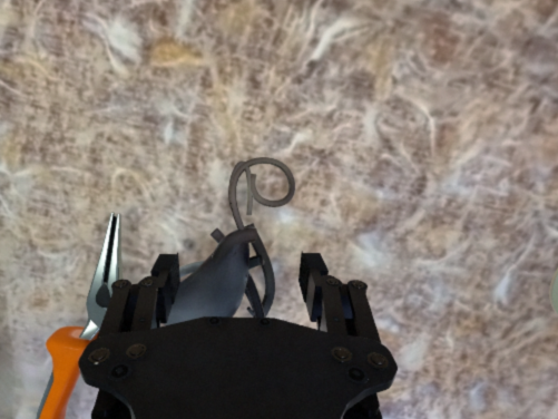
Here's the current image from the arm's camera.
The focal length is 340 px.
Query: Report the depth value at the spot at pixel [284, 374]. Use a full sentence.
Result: The z-distance from the camera to the spot at pixel [284, 374] is 90 mm.
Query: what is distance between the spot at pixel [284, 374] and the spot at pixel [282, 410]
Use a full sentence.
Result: The segment joining the spot at pixel [284, 374] and the spot at pixel [282, 410] has a length of 11 mm.
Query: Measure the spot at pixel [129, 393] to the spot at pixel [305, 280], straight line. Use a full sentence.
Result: distance from the spot at pixel [129, 393] to the spot at pixel [305, 280] is roughly 88 mm
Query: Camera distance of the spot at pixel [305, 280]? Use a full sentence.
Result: The spot at pixel [305, 280] sits 152 mm from the camera.
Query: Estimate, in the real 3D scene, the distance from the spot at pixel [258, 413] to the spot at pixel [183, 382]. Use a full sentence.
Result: A straight line from the spot at pixel [258, 413] to the spot at pixel [183, 382] would be 21 mm long.
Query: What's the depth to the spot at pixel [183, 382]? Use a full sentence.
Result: From the lens, the spot at pixel [183, 382] is about 84 mm away.
